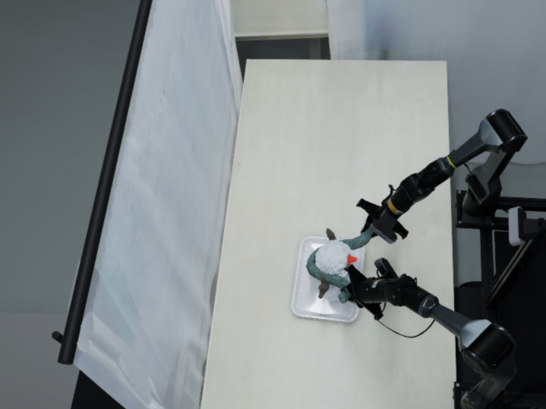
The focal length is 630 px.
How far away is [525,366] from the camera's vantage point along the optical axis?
68.37 inches

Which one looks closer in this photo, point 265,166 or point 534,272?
point 534,272

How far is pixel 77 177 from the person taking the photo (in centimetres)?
305.1

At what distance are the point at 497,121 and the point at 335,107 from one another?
740mm

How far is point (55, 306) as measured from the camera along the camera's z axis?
8.999ft

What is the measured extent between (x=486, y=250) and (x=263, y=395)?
79.7 cm

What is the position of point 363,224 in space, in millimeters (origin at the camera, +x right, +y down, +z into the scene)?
(283, 63, 1990)

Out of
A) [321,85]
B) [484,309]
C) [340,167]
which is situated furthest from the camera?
[321,85]

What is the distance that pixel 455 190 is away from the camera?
2.849m

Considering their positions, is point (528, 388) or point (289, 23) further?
point (289, 23)

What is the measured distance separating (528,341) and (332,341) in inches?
21.63

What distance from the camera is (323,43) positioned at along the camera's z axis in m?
3.310

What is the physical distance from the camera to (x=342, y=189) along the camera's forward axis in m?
2.055

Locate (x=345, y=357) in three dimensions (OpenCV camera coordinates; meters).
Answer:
(0.209, 0.440, 1.795)

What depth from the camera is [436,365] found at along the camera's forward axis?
69.47 inches

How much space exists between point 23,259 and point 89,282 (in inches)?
82.75

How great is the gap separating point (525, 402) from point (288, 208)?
2.924 feet

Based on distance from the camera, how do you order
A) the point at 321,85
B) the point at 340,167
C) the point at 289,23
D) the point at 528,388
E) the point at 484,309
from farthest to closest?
1. the point at 289,23
2. the point at 321,85
3. the point at 340,167
4. the point at 484,309
5. the point at 528,388

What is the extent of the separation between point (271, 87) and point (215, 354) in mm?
974

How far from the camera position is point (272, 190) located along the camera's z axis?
207.5cm

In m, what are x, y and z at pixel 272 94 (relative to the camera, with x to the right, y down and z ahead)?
(-0.003, -0.386, 2.258)

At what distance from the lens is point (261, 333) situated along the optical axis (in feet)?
6.067

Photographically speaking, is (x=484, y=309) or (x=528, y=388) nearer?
(x=528, y=388)
